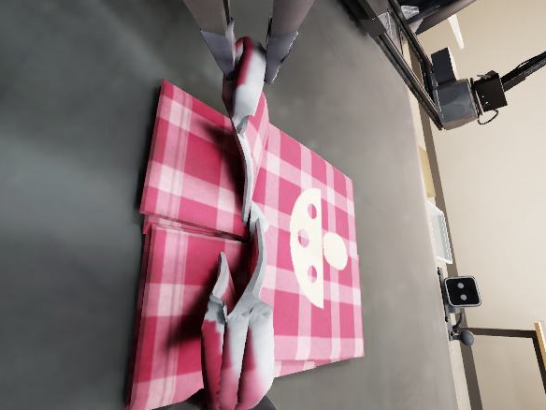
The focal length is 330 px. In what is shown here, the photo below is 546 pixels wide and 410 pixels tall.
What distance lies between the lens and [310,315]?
23.6cm

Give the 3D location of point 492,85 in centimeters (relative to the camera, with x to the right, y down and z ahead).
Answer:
(49.5, -27.1, 73.5)

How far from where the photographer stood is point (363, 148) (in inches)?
16.66

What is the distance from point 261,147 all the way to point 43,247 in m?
0.126

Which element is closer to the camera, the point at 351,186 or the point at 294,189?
the point at 294,189

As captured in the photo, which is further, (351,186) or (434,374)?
(434,374)

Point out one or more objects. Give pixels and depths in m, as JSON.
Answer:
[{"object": "folded pink plaid cloth", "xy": [248, 292], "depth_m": 0.137}]

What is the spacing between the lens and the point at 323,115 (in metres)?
0.351

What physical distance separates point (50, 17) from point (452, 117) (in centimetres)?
84.5

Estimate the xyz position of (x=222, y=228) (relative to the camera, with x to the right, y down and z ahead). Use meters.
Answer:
(-0.030, 0.014, 0.197)

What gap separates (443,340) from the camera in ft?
1.733

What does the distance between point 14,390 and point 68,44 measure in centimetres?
14.7

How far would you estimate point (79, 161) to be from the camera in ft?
0.486

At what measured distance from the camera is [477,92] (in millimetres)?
757

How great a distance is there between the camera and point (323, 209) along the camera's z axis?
10.82 inches

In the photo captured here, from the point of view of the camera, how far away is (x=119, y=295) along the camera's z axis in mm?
154

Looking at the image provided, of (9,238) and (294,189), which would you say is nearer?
(9,238)

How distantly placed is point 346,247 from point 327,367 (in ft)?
0.318
